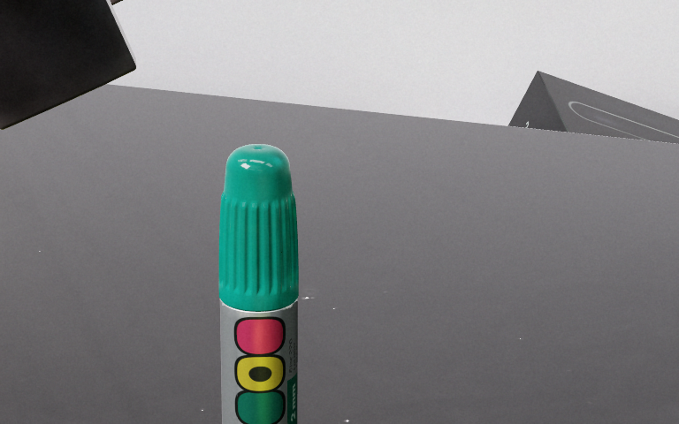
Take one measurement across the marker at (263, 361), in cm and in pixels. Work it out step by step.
Real size ≈ 1.7 cm
Opposite edges: (221, 361), (297, 361)
Size in pixels = 297 − 221 = 76 px
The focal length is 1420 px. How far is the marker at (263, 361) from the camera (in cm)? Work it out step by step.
Depth = focal length × real size / size in pixels = 1420 × 1.7 / 76 = 31.8 cm
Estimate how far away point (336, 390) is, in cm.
45.6
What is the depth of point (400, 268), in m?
0.56
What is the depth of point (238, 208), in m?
0.30
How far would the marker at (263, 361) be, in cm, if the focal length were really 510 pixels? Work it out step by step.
Depth = focal length × real size / size in pixels = 510 × 1.7 / 76 = 11.4 cm
